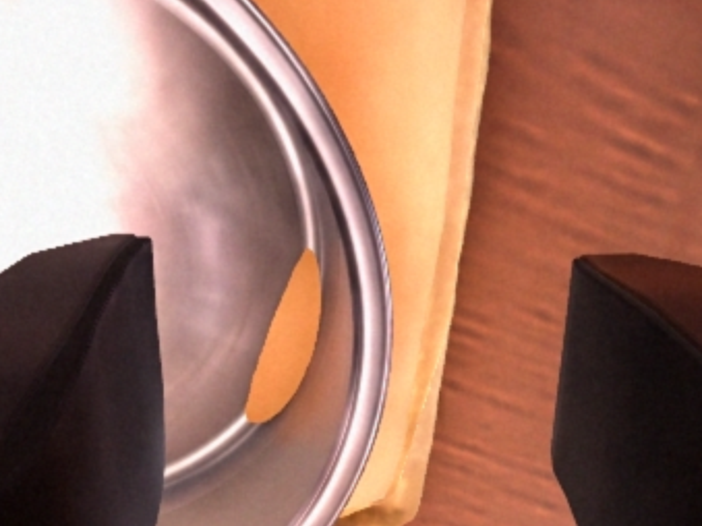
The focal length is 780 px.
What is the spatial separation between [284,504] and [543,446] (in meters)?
0.052

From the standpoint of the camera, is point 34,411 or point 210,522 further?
point 210,522

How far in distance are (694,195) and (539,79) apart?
0.029 meters

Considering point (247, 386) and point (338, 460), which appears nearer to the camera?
point (338, 460)

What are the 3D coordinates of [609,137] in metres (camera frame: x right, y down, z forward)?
(0.036, -0.018, 0.112)

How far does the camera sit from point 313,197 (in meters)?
0.106

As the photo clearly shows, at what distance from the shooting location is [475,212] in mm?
115

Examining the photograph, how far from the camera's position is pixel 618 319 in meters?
0.060

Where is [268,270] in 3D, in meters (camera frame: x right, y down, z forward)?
(-0.012, 0.001, 0.110)

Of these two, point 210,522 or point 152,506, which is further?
point 210,522

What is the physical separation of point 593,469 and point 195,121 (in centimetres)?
6.5

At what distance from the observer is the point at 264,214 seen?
107mm

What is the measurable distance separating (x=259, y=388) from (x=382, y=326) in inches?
1.57

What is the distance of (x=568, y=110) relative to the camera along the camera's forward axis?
0.364ft

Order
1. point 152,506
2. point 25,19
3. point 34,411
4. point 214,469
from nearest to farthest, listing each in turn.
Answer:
point 34,411 < point 152,506 < point 25,19 < point 214,469

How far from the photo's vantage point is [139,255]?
68 millimetres

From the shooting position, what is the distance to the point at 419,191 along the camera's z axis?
0.353 ft

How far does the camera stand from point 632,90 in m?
0.110

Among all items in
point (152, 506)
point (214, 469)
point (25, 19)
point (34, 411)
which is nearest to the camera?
point (34, 411)

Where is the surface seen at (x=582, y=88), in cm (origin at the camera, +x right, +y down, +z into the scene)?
(3.2, -2.4, 11.0)

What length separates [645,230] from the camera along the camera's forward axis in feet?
0.385

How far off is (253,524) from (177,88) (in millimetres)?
57

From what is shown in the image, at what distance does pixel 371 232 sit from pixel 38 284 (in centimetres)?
3.3
